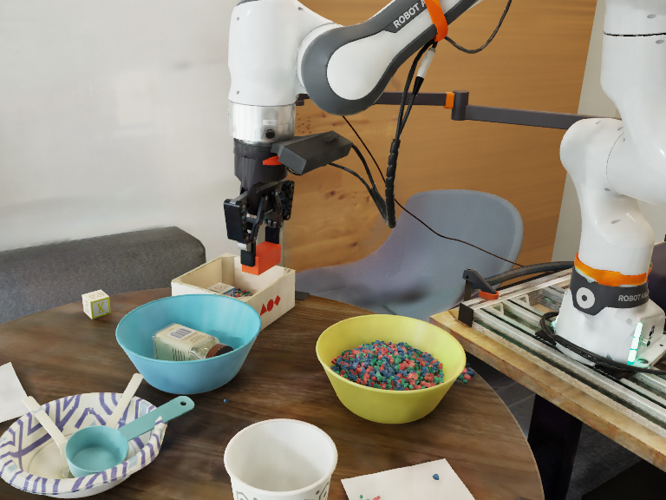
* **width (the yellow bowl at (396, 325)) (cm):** 16.2
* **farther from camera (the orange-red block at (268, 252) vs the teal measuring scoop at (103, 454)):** orange-red block
